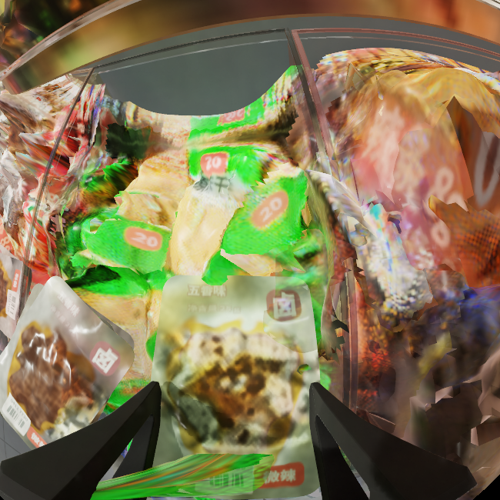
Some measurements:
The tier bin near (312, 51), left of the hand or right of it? right
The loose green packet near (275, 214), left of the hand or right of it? right
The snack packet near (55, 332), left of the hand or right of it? left
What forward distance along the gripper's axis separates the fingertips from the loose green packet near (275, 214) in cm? 5.5
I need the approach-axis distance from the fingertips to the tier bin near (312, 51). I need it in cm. 6.3
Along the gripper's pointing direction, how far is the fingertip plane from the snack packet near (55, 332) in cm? 1.9
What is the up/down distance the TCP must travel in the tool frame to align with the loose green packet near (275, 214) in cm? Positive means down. -6.9
